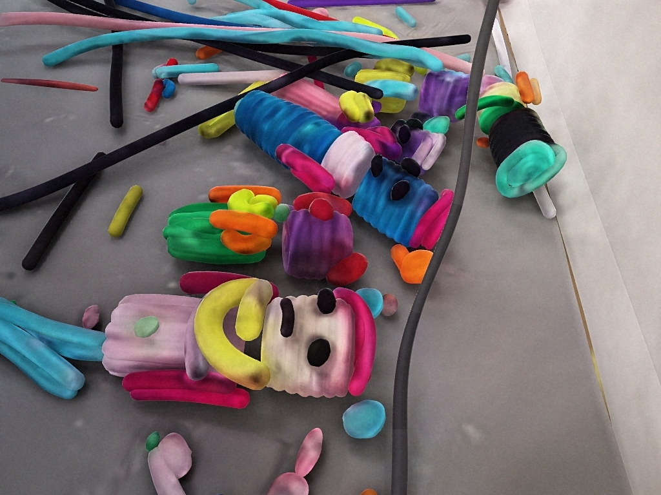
(1) From the camera, how far is the dark grey power cord at (458, 198)? [centimeters] Use a full sentence.
Solution: Measured from the camera, the dark grey power cord at (458, 198) is 16.9 centimetres away.
(2) Let me check the distance from the black doll at (519, 131) to the blue doll at (409, 200). [centimeters] Use a full sentence.
Solution: Measured point to point, the black doll at (519, 131) and the blue doll at (409, 200) are 8.7 centimetres apart.
(3) Find the distance between the long black pipe cleaner at (164, 134) and point (199, 446). [centimeters] Use a full sentence.
Solution: The distance of the long black pipe cleaner at (164, 134) from point (199, 446) is about 15.4 centimetres.
(4) Please report the distance between the lens and the black doll at (519, 131). [centimeters] Use a full sentence.
Solution: From the viewpoint of this photo, the black doll at (519, 131) is 28.4 centimetres away.
(5) Tell me if the light blue strand at (301, 33) is farther away than the blue doll at (409, 200). Write 1 for yes and 0 for no.
Solution: 1
(6) Distance of the light blue strand at (301, 33) relative to the dark grey power cord at (458, 198)? [centimeters] Use a full sentence.
Solution: The 3D distance between the dark grey power cord at (458, 198) and the light blue strand at (301, 33) comes to 19.1 centimetres.
